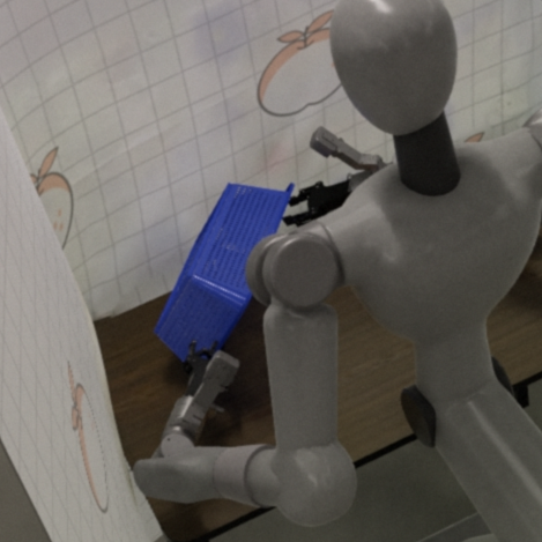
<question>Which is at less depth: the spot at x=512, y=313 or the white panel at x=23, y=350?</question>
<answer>white panel at x=23, y=350</answer>
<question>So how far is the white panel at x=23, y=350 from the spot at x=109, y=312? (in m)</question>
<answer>1.00</answer>
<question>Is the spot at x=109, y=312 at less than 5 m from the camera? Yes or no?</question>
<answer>Yes.</answer>
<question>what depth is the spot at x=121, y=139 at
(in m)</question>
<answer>2.30</answer>
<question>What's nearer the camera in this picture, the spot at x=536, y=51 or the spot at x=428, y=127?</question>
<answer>spot at x=428, y=127</answer>
